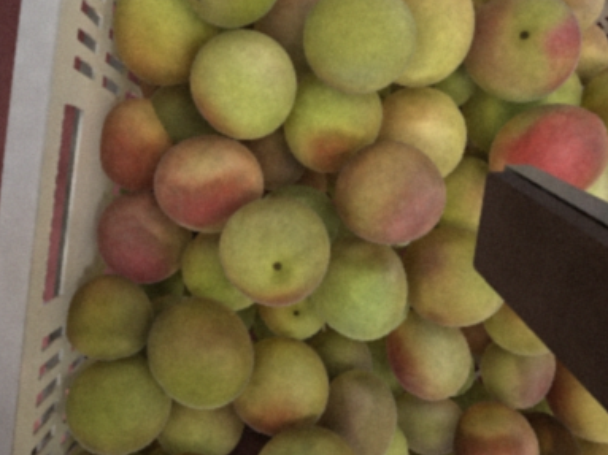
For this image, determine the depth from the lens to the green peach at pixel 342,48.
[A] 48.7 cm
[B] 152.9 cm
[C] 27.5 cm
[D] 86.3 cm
[C] 27.5 cm
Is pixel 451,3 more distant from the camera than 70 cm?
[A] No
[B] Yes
[A] No
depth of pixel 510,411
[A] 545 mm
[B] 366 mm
[B] 366 mm
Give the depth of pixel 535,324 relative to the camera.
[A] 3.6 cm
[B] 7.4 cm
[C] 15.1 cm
[B] 7.4 cm
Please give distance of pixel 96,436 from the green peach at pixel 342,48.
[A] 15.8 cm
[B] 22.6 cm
[B] 22.6 cm
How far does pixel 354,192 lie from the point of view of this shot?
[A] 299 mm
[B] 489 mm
[A] 299 mm
